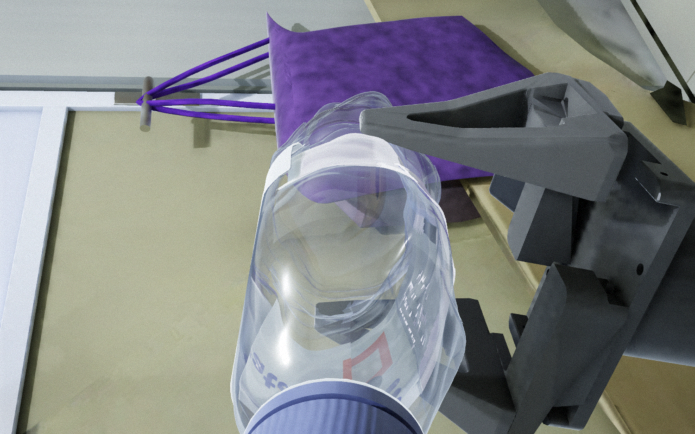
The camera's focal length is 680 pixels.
closest to lens, point [83, 127] or the clear plastic bottle at [348, 190]: clear plastic bottle at [348, 190]
dist the clear plastic bottle at [348, 190] to point [583, 306] (inches): 4.5
line length point [566, 144] to point [642, 89] (inches): 44.8
measured distance point [83, 127] to point [16, 175] (inches): 5.2
point [538, 237] to point [207, 426] dist (inches): 26.7
depth offset point [207, 426] relative to point [583, 306] (inches): 24.5
measured depth of point [566, 144] (inches): 7.7
which nearer point [538, 237] or point [642, 89]: point [538, 237]
